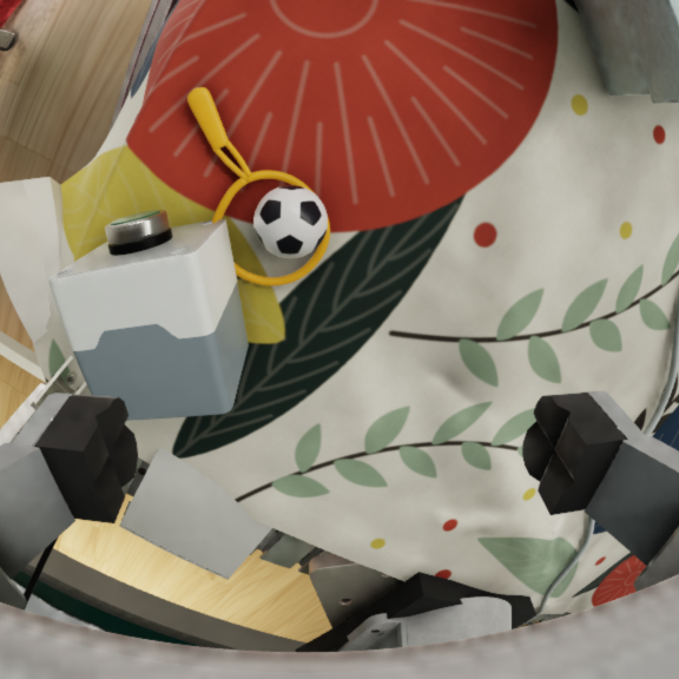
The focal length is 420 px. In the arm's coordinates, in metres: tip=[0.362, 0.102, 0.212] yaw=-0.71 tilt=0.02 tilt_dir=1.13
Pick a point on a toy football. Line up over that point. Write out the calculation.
Toy football: pixel (301, 222)
Where the gripper would land: (318, 245)
Error right in the picture ≈ -0.008 m
Error up in the picture ≈ 0.014 m
Picture right, in the arm's axes = (cos(yaw), sin(yaw)) = (cos(-0.71), sin(-0.71)) = (0.758, -0.652)
Picture up, in the arm's axes = (-sin(yaw), cos(yaw)) = (0.652, 0.758)
Move = error right · picture right + error up · picture up = -0.008 · (0.758, -0.652) + 0.014 · (0.652, 0.758) = (0.003, 0.016) m
New position = tip + move = (0.362, 0.102) + (0.003, 0.016) = (0.365, 0.118) m
Length of the move = √(0.003² + 0.016²) = 0.016 m
Lined up before moving (within 0.02 m)? 0.016 < 0.02, so yes
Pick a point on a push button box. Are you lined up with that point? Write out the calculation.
Push button box: pixel (184, 315)
Where the gripper would land: (318, 245)
Error right in the picture ≈ -0.053 m
Error up in the picture ≈ -0.014 m
Picture right, in the arm's axes = (cos(yaw), sin(yaw)) = (cos(-0.71), sin(-0.71)) = (0.758, -0.652)
Picture up, in the arm's axes = (-sin(yaw), cos(yaw)) = (0.652, 0.758)
Move = error right · picture right + error up · picture up = -0.053 · (0.758, -0.652) + (-0.014) · (0.652, 0.758) = (-0.049, 0.024) m
New position = tip + move = (0.362, 0.102) + (-0.049, 0.024) = (0.313, 0.126) m
Length of the move = √((-0.049)² + 0.024²) = 0.055 m
Lined up (within 0.02 m)? 0.055 ≥ 0.02, so no
